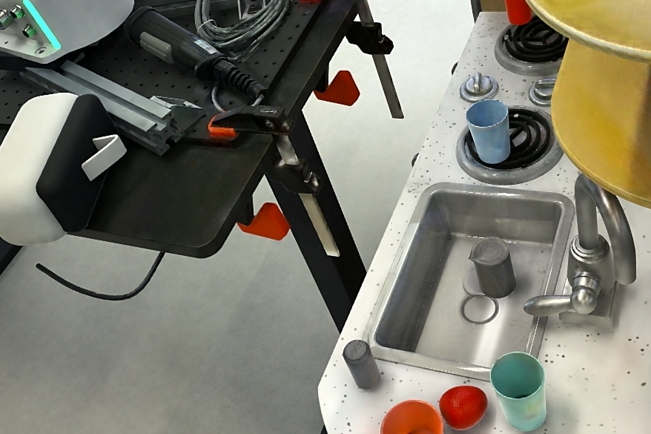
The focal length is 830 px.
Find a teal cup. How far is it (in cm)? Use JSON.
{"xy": [523, 413], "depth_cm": 74.6}
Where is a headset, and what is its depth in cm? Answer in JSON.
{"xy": [44, 187], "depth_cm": 86.4}
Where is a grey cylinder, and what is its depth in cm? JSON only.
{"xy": [502, 283], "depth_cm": 95.1}
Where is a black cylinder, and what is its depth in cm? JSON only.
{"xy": [181, 41], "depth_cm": 104.3}
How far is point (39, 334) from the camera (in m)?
1.807
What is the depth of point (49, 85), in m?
1.100
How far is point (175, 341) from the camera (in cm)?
169.4
